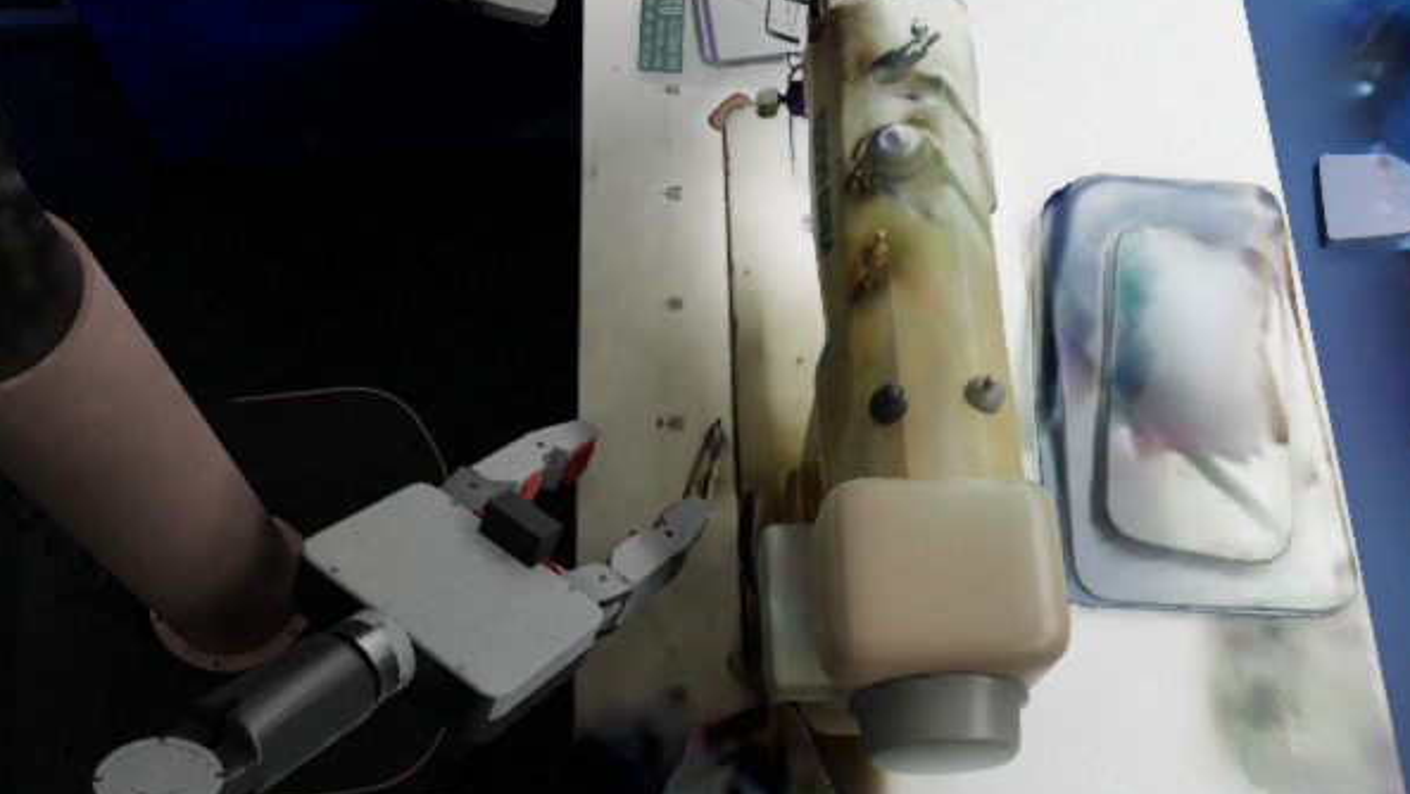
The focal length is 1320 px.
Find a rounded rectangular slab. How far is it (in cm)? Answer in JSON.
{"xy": [1094, 555], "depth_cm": 90.7}
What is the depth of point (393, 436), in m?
1.533
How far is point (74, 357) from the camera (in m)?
0.913
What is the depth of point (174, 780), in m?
0.582
